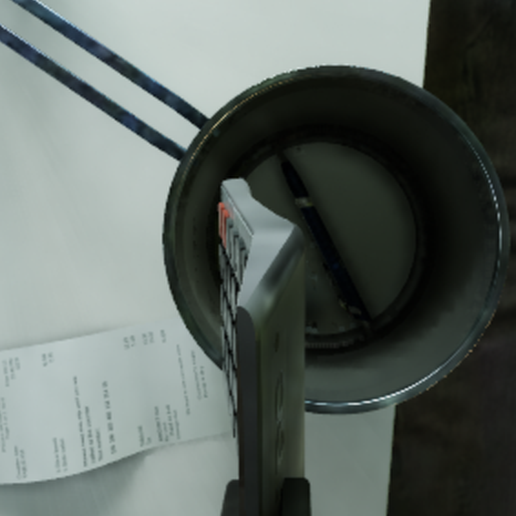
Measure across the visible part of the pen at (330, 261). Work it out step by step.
Actual size ≈ 13.8 cm
Edge pixels: (275, 150), (368, 337)
Apparent size = √((368 − 275)² + (337 − 150)²) = 209 px
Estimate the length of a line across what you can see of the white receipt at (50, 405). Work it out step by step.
Actual size ≈ 8.1 cm
Edge pixels: (39, 344), (63, 477)
Apparent size = √((63 − 39)² + (477 − 344)²) = 135 px
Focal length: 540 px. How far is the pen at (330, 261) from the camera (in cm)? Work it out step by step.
Depth = focal length × actual size / apparent size = 540 × 13.8 / 209 = 35.7 cm
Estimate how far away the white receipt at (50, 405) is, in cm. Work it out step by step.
Depth = focal length × actual size / apparent size = 540 × 8.1 / 135 = 32.4 cm
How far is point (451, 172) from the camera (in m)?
0.31
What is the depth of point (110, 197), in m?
0.37
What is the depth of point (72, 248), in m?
0.36
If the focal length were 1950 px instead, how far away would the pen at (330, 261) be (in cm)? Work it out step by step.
Depth = focal length × actual size / apparent size = 1950 × 13.8 / 209 = 128.8 cm
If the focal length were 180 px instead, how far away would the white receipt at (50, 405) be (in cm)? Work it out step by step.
Depth = focal length × actual size / apparent size = 180 × 8.1 / 135 = 10.8 cm
